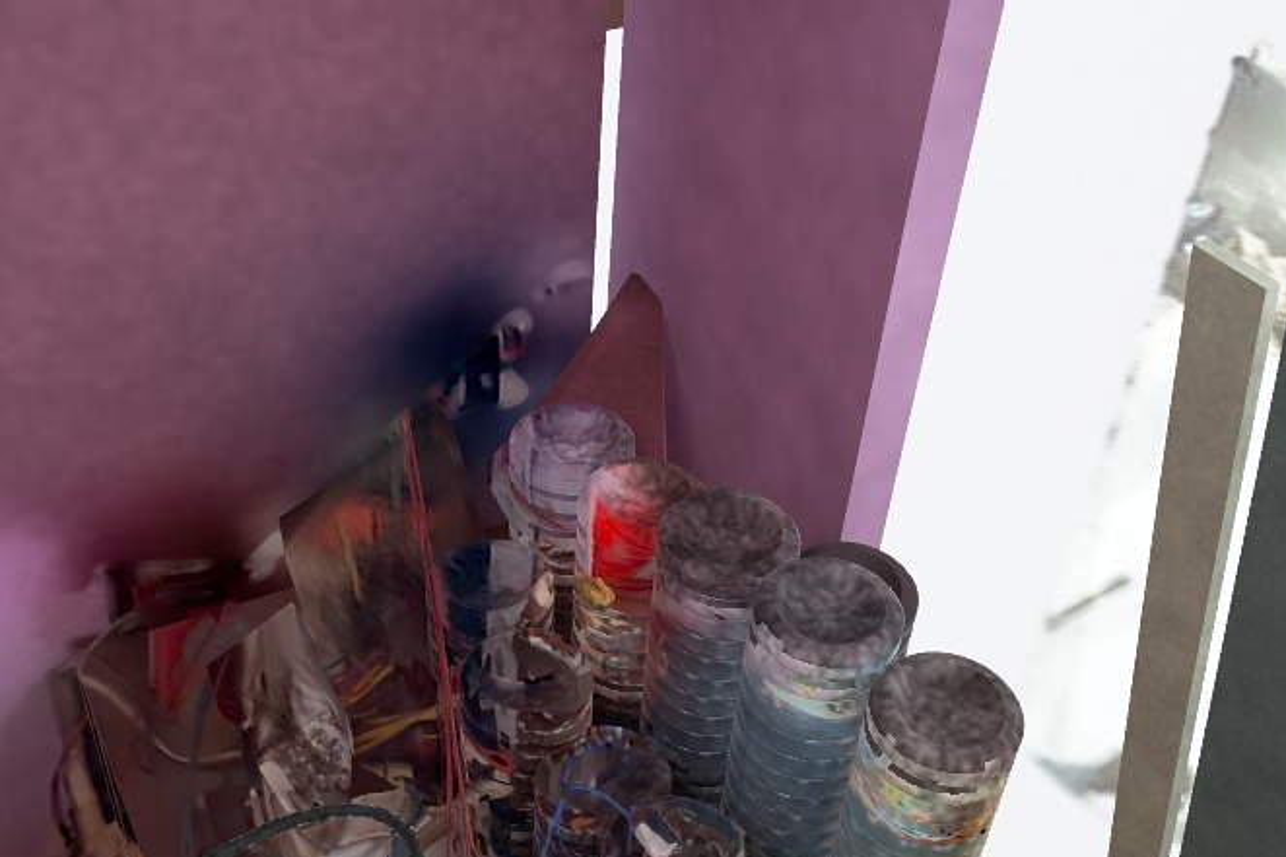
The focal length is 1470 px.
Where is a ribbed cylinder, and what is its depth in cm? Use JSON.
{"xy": [933, 811], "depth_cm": 121.1}
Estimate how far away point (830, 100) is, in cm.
137.3
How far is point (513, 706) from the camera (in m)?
1.415
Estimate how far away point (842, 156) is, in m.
1.381
